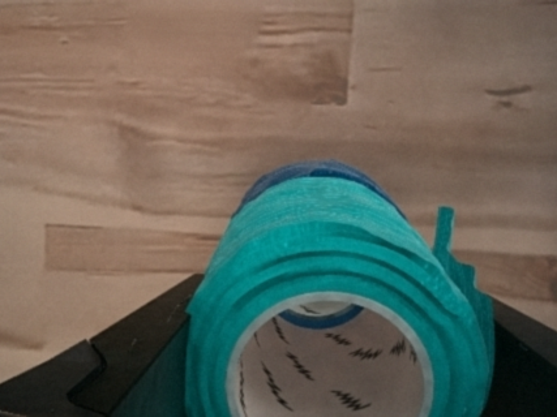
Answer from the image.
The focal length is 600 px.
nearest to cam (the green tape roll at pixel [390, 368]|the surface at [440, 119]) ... the green tape roll at pixel [390, 368]
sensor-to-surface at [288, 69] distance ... 19.1 centimetres
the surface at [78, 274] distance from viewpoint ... 20.2 centimetres
